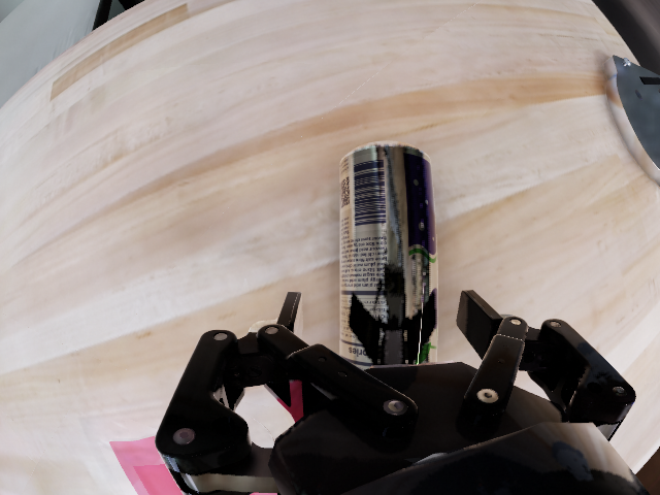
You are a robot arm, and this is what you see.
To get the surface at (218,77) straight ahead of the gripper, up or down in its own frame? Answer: Move the gripper up.
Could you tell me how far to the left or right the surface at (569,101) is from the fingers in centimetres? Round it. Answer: Just about 21 cm right.
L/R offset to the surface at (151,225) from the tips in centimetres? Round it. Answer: Around 16 cm left.
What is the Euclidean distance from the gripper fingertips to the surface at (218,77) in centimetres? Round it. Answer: 21 cm, roughly.
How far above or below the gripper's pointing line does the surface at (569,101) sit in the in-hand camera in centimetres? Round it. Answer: Just 16 cm up.
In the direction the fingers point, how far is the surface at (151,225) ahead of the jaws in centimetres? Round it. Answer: 4 cm.
